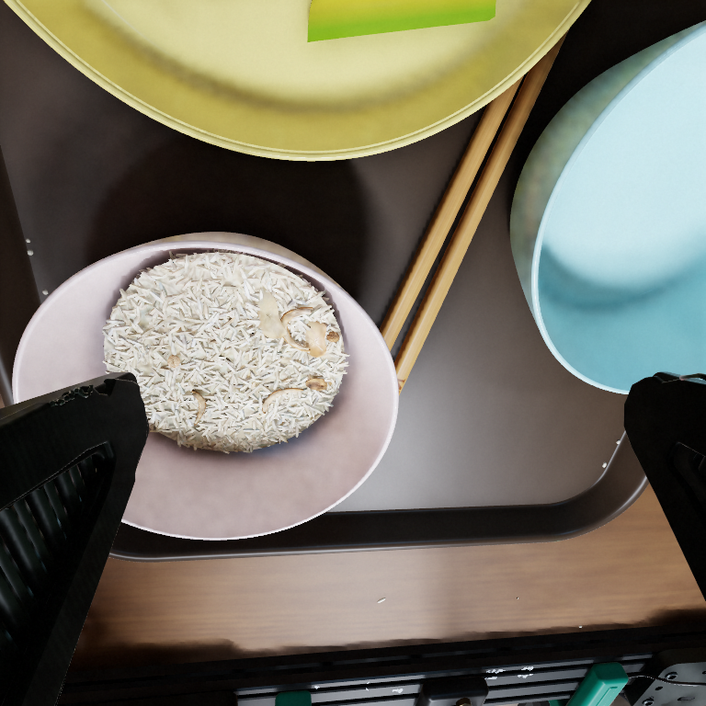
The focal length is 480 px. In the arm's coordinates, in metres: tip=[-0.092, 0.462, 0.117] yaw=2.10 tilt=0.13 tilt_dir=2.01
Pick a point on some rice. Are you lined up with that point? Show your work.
Rice: pixel (261, 376)
Going straight down, the gripper lands at: (337, 230)
Gap right in the image ≈ -0.032 m
Gap up in the image ≈ -0.053 m
Image right, in the arm's axes = (cos(yaw), sin(yaw)) = (cos(2.10), sin(2.10)) = (-0.505, 0.863)
Image up, in the arm's axes = (-sin(yaw), cos(yaw)) = (-0.863, -0.505)
Move = gap right × image right + gap up × image up = -0.032 × (-0.505, 0.863) + (-0.053) × (-0.863, -0.505) = (0.062, -0.001) m
Target = tip + move = (-0.092, 0.462) + (0.062, -0.001) = (-0.030, 0.461) m
Distance to move = √(0.062² + (-0.001)²) = 0.062 m
Lined up (within 0.02 m)? 0.062 ≥ 0.02, so no
